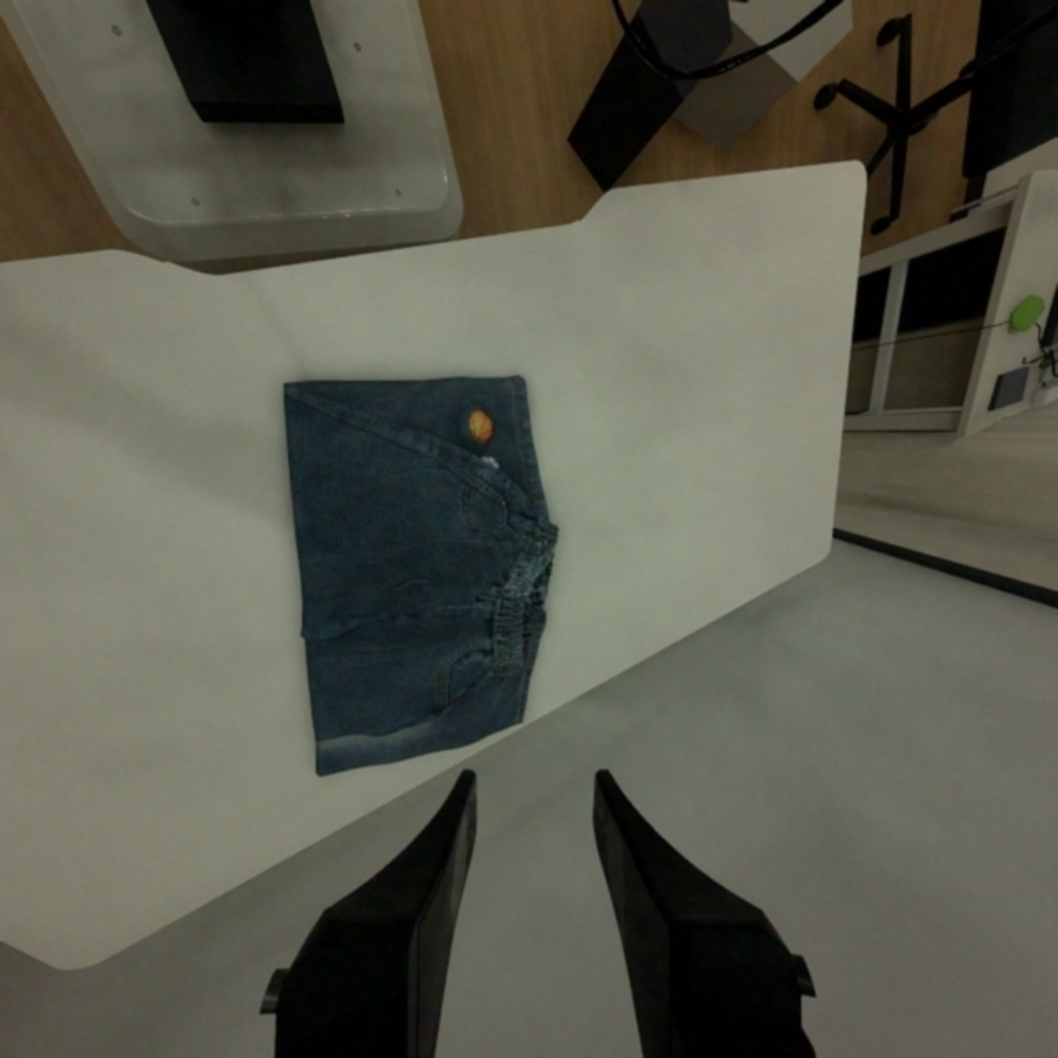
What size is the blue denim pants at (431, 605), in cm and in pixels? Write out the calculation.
Real span ≈ 41.8 cm
Endpoints: (414, 380), (442, 750)
Span in pixels = √((442 - 414)² + (750 - 380)²) = 371 px
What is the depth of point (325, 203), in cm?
48.5
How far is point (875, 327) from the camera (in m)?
1.106
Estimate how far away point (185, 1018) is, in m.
0.327
